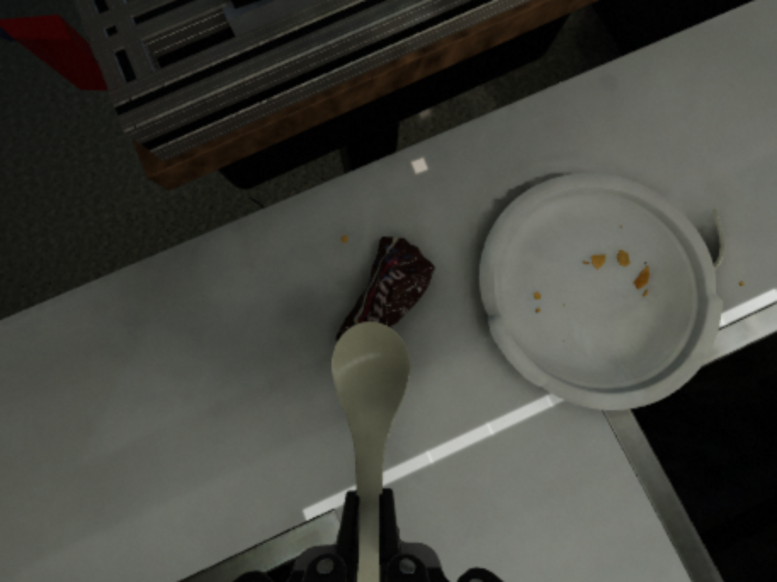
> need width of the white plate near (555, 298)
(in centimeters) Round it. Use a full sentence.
The physical width of the white plate near (555, 298) comes out to 15 cm.
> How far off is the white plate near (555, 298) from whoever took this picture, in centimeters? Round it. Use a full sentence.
In this image, the depth of the white plate near (555, 298) is roughly 18 cm.
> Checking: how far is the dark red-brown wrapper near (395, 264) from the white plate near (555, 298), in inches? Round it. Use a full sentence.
Measured in 3D, the distance from the dark red-brown wrapper near (395, 264) to the white plate near (555, 298) is 4 in.
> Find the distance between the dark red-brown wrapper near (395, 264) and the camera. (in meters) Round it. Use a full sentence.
The depth of the dark red-brown wrapper near (395, 264) is 0.17 m.
